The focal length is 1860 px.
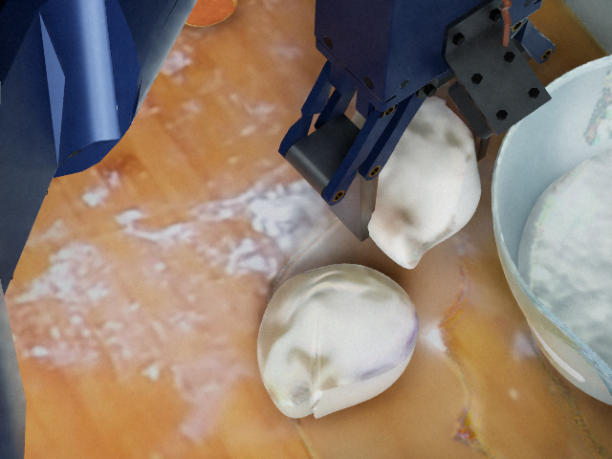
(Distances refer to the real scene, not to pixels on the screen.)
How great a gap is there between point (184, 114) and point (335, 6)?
0.197m

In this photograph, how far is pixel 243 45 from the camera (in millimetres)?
867

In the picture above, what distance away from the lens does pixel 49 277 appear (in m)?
0.799

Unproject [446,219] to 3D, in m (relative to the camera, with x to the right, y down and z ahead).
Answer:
(0.058, -0.004, 0.769)

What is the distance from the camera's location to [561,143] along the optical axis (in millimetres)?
788

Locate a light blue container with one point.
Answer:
(528, 155)

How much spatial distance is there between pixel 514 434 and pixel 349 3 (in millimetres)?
212

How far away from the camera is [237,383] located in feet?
2.545

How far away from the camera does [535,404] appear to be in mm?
775

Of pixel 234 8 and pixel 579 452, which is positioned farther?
pixel 234 8

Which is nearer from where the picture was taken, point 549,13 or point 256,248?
point 256,248

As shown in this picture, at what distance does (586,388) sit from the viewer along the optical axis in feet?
2.509

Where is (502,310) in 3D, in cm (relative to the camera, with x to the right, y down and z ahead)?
(8.4, 3.5, 79.8)

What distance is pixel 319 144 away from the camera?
2.374ft

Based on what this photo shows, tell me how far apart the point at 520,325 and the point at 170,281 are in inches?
5.94

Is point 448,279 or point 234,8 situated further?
point 234,8

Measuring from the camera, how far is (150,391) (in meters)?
0.773

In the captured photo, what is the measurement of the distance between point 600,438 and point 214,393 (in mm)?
160
